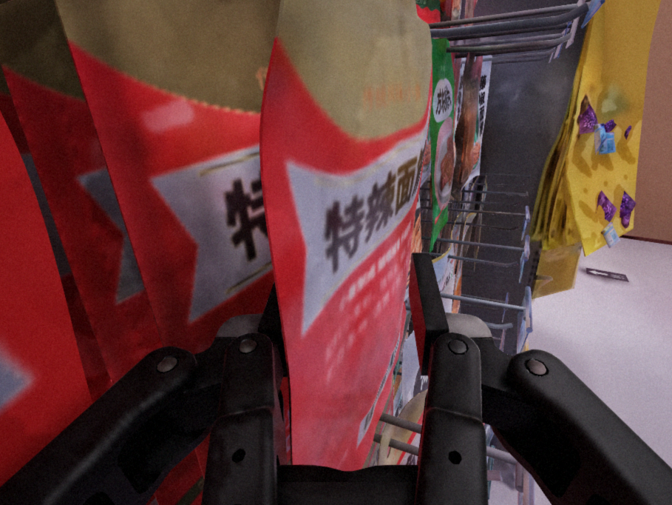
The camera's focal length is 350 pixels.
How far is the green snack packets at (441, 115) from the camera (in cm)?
45.9
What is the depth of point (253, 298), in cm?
12.8
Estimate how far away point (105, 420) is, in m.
0.073
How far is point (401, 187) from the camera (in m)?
0.158
